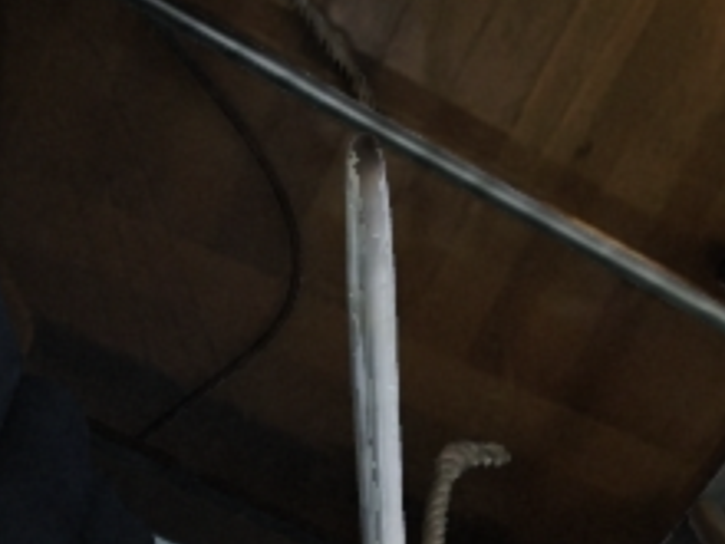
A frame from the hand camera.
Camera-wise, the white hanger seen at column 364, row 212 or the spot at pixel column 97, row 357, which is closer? The white hanger seen at column 364, row 212 is nearer.
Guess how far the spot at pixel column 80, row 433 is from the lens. I'd estimate 0.449 m.
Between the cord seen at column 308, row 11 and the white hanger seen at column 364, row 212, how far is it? Approximately 0.770 m.
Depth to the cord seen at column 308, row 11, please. I'd say 0.985 m.
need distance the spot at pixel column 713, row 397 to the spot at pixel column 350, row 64 About 0.387 m, straight-line.
